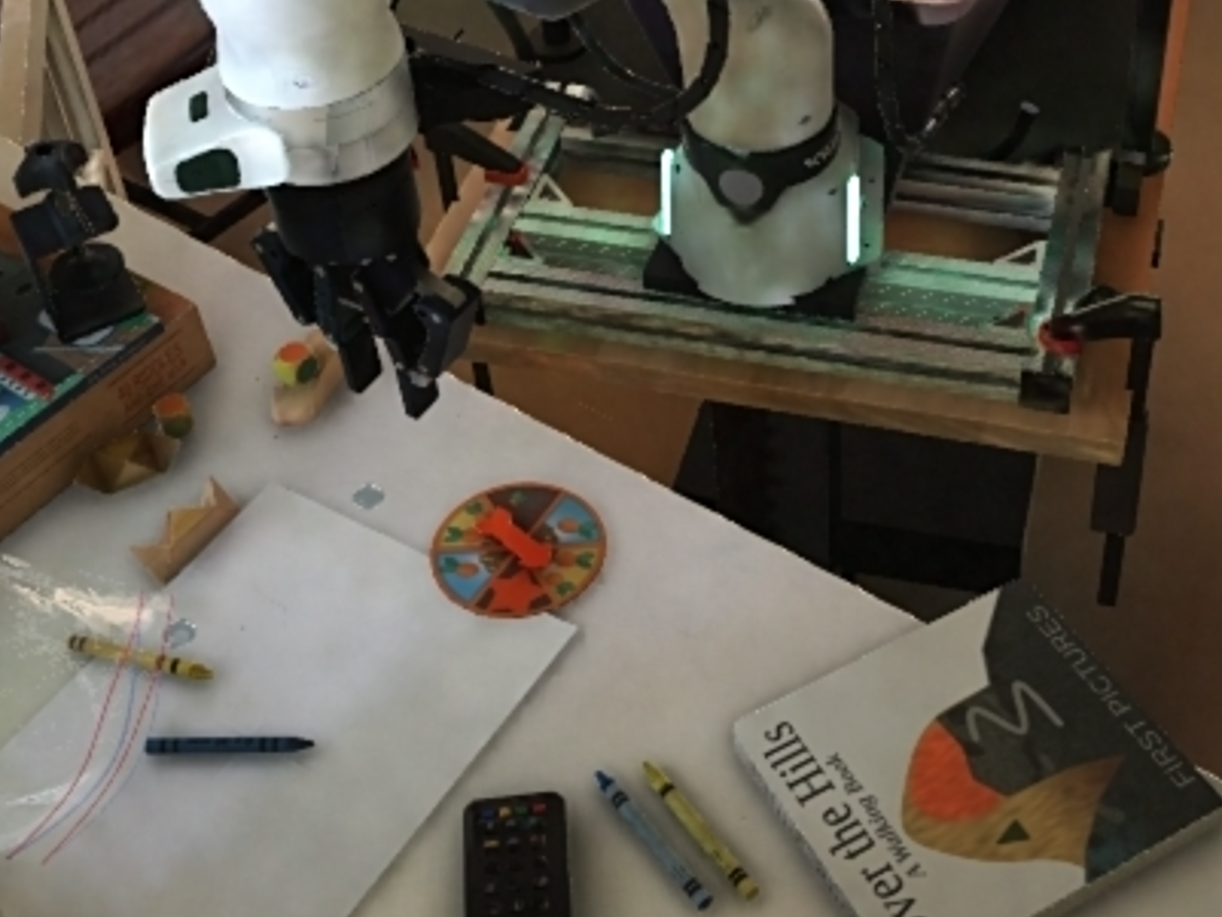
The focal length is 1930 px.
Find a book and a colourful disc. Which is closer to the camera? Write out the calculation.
Book: pixel (1007, 729), depth: about 94.9 cm
Colourful disc: pixel (534, 568), depth: about 105.2 cm
Compare the depths: 94.9 < 105.2
Closer: book
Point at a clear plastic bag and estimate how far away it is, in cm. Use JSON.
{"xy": [13, 747], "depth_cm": 93.7}
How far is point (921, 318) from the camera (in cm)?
153.3
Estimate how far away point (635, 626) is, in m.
1.029
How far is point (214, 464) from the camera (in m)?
1.137
